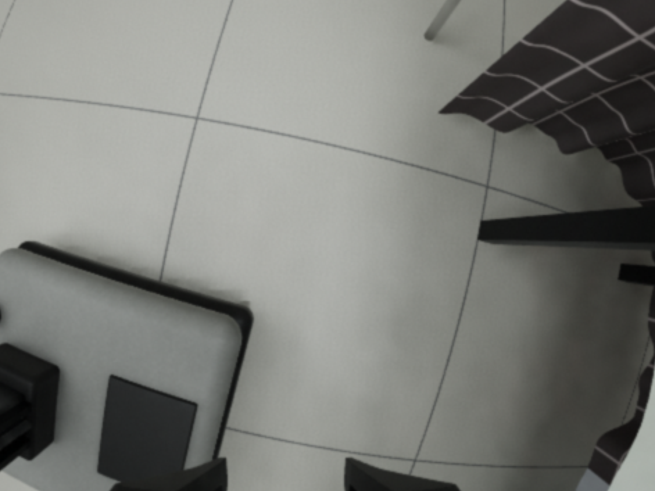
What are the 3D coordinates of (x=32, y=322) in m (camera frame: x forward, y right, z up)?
(0.554, -0.483, -0.128)

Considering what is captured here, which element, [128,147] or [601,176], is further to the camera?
[601,176]

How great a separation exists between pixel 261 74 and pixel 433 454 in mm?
876

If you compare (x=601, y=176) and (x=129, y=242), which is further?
(x=601, y=176)

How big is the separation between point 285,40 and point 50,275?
627mm

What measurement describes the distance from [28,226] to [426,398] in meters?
0.93

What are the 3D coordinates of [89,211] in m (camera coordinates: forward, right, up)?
(0.745, -0.481, 0.071)

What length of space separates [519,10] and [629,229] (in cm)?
70.0

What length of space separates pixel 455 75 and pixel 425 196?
273 millimetres

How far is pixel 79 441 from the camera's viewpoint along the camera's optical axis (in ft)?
1.85

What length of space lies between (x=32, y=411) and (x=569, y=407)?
1.10m

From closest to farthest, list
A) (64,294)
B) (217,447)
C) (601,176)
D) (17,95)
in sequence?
(64,294)
(217,447)
(17,95)
(601,176)

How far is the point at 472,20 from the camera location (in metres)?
0.81

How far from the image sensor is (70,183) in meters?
0.74

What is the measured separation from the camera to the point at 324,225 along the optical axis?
785mm

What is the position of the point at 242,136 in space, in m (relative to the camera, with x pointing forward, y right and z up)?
(0.769, -0.162, 0.210)

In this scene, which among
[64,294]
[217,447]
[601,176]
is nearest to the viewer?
[64,294]

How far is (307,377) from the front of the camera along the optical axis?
30.99 inches

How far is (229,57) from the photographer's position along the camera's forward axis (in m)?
0.76

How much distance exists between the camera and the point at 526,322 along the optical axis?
2.705 feet

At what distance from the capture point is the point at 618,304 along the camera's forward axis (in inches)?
33.36

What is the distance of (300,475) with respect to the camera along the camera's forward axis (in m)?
0.79

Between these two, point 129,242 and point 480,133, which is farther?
point 480,133
